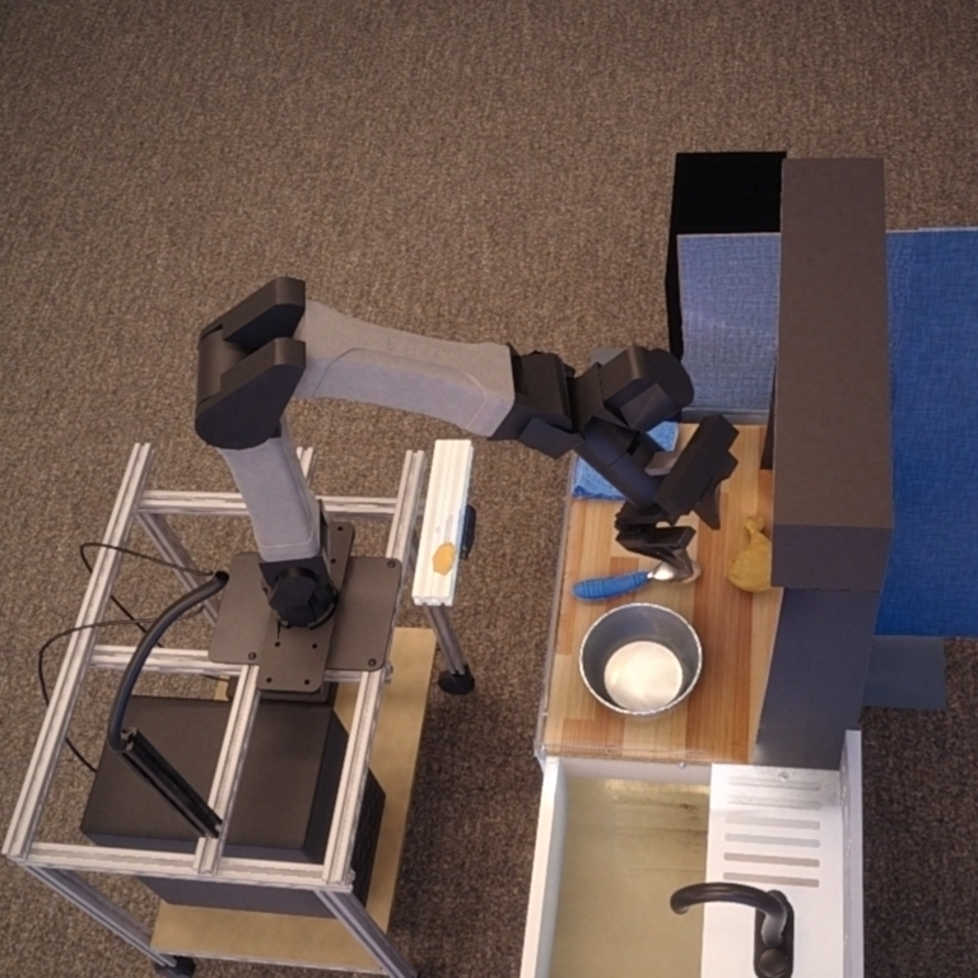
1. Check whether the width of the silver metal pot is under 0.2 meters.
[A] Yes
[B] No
A
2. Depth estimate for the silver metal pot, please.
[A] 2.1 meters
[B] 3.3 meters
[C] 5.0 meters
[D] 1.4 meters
D
